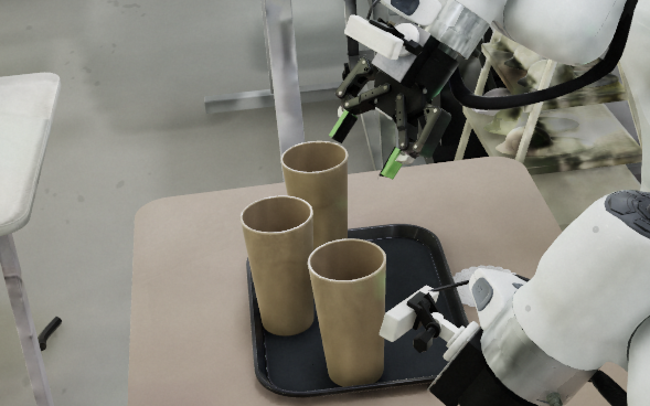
Is point (198, 308) or is point (552, 83) the farther one from the camera?
Point (552, 83)
Tell me the distance from the viewpoint to the brown cup at (280, 216).
1.47 m
Point (334, 199) is how far from the camera?
1.53 m
need distance the brown cup at (280, 216) to point (331, 157)
0.15 m
